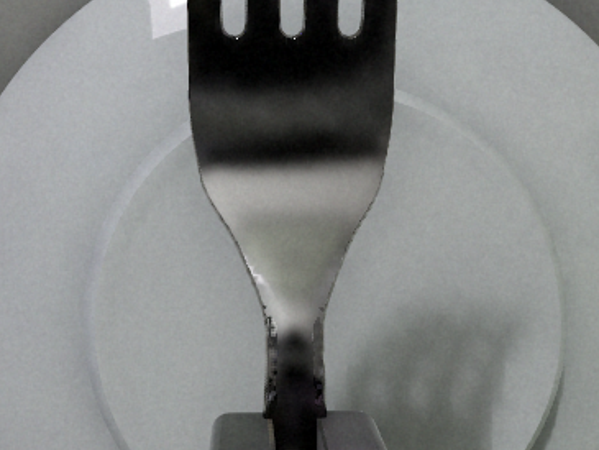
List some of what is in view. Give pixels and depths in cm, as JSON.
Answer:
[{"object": "fork", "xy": [278, 99], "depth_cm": 11.7}]

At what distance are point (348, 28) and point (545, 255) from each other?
0.166 ft

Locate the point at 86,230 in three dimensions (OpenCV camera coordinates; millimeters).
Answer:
(-36, 1, 168)

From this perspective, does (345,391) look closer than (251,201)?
No

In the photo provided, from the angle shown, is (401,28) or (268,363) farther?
(401,28)

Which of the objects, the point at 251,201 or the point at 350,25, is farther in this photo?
the point at 350,25

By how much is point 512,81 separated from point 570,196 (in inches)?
0.87

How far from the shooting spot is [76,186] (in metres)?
0.17

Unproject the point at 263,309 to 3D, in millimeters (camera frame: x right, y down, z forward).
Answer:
(-4, 9, 112)

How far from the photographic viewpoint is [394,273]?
167 mm

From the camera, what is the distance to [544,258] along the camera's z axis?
0.550ft

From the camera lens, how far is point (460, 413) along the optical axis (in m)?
0.17

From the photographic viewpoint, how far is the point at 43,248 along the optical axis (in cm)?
16.8

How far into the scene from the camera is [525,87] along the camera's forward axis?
0.17 m

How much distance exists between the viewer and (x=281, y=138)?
11.8cm

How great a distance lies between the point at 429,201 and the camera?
16.7 centimetres

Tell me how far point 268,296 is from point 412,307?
0.196 ft
